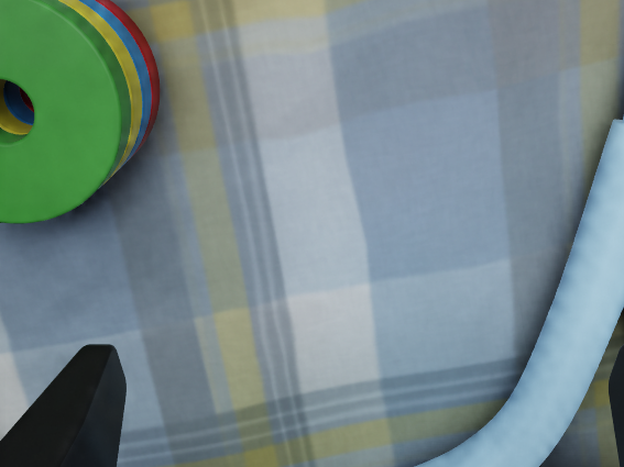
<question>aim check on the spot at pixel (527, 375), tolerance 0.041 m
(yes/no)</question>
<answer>No</answer>
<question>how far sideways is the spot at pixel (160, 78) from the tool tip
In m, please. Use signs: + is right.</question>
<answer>-0.045</answer>
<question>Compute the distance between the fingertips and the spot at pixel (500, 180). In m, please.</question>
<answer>0.083</answer>
